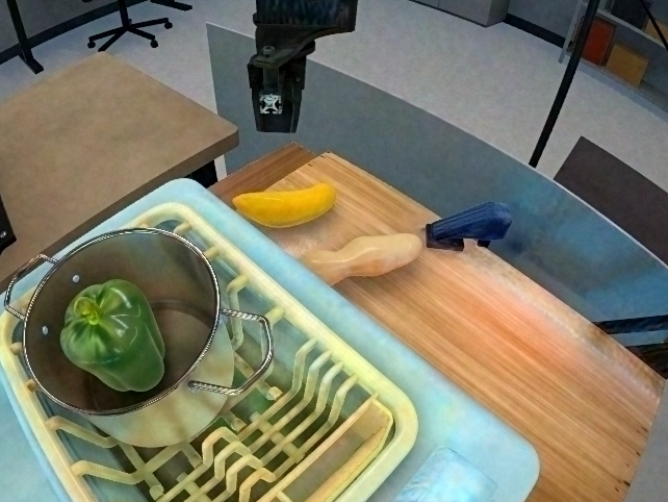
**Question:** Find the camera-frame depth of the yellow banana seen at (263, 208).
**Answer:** 314 millimetres

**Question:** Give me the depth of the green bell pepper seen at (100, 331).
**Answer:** 160 millimetres

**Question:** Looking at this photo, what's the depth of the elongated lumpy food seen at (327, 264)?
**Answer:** 281 millimetres

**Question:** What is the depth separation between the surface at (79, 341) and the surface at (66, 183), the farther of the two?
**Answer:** 240 millimetres

